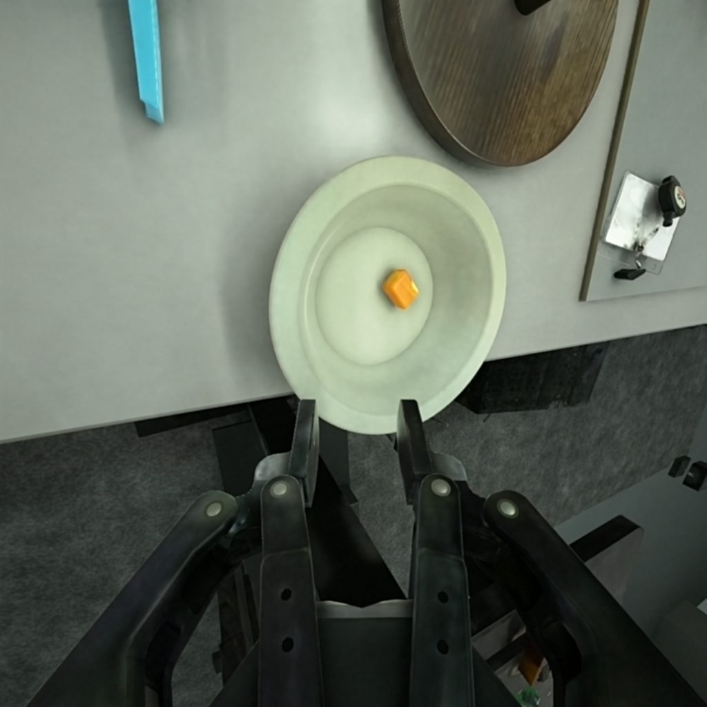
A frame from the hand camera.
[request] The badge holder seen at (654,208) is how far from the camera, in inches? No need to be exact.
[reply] 12 inches
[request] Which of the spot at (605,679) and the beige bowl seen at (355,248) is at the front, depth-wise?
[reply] the spot at (605,679)
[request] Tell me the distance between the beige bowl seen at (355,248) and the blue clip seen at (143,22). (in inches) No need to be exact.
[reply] 5 inches
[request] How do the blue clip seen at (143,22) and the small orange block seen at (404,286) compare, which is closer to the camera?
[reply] the blue clip
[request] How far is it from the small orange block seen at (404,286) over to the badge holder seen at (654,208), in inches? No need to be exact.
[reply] 10 inches
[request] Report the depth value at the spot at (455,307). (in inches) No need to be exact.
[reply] 9 inches
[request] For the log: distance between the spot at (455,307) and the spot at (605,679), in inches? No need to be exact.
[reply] 8 inches
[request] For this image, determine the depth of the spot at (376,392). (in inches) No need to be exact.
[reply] 9 inches
